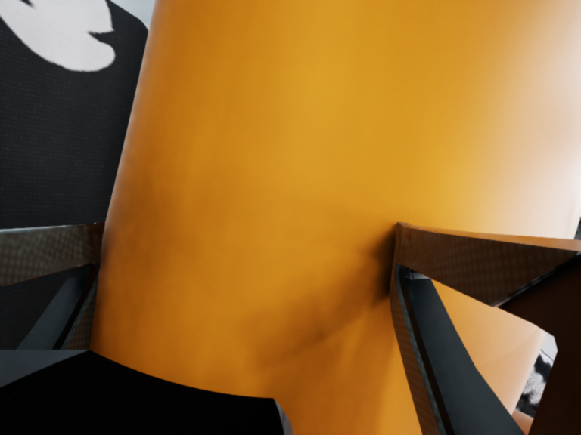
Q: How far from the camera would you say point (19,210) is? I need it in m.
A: Roughly 0.158 meters
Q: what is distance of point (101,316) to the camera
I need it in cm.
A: Roughly 8.4 centimeters
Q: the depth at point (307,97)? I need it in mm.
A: Roughly 84 millimeters
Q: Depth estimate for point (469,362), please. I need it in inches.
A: Roughly 2.9 inches
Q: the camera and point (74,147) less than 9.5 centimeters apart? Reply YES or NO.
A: NO
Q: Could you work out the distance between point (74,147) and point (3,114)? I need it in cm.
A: Roughly 2.8 centimeters
